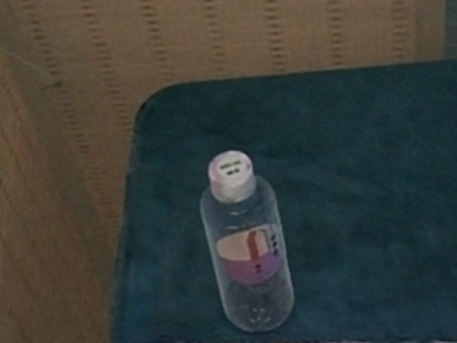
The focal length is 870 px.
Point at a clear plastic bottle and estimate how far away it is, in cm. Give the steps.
Pixel: (243, 251)
Edges: (213, 262), (284, 247)
Apparent size = √((284 − 213)² + (262 − 247)²) = 73 px
Physical size ≈ 5.5 cm
Depth = focal length × physical size / apparent size = 870 × 5.5 / 73 = 65.5 cm
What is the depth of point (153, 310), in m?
0.733
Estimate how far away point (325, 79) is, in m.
0.897
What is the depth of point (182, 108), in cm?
89.7
